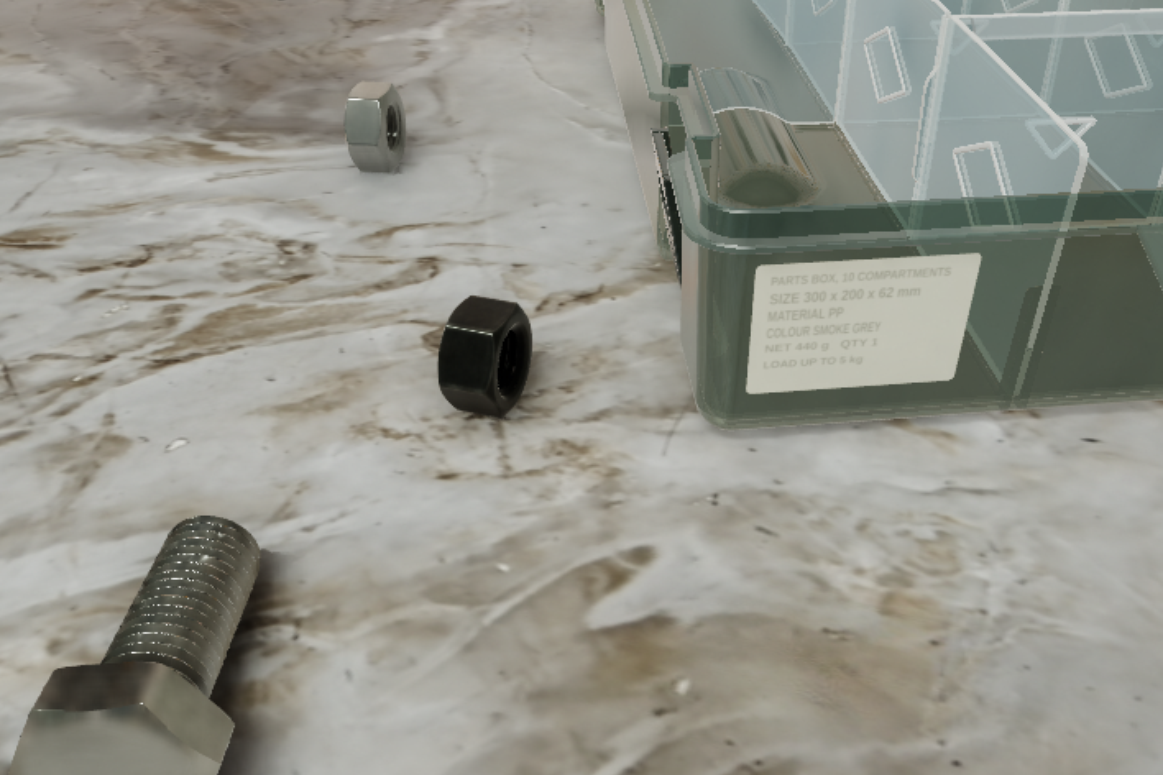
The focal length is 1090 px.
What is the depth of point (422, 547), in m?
0.194
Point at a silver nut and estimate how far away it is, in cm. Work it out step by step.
Position in the image: (375, 132)
Endpoints: (375, 82), (375, 172)
Span in the image = 172 − 82 = 90 px
Physical span ≈ 2.4 cm
Depth = focal length × physical span / span in the image = 1090 × 2.4 / 90 = 29.1 cm
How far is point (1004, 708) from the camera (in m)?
0.167
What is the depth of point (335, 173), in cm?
31.3
